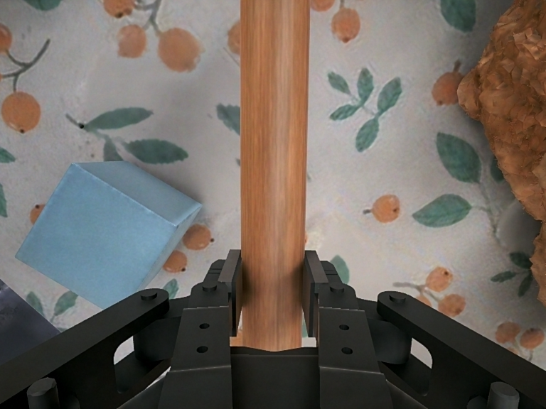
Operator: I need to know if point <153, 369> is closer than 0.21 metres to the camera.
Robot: yes
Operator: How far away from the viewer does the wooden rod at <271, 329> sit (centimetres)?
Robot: 13.9 centimetres
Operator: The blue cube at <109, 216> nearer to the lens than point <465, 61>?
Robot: yes
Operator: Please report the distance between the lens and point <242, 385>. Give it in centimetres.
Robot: 7.0 centimetres
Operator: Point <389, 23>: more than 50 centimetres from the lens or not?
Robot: no
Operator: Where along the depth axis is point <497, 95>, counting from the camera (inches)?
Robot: 7.8 inches
